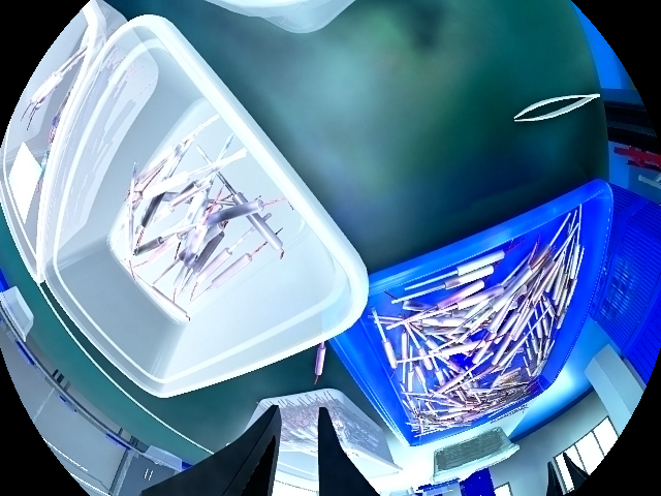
Measured from the camera, the metal tweezers located at x=525, y=111 is 9 cm away.
Along the camera's viewing axis, the slim white cylinder located at x=488, y=259 is 13 cm out.
The distance between the lens and the cylindrical components located at x=193, y=243 is 11 cm.
The 3D distance between the slim white cylinder located at x=488, y=259 and the cylindrical components located at x=193, y=243 comes to 17 cm.
Of the surface at x=349, y=78 and the surface at x=491, y=428, the more distant from the viewpoint is the surface at x=491, y=428.
The additional distance from the camera to the surface at x=369, y=257, beyond the surface at x=281, y=85, is 4 cm.
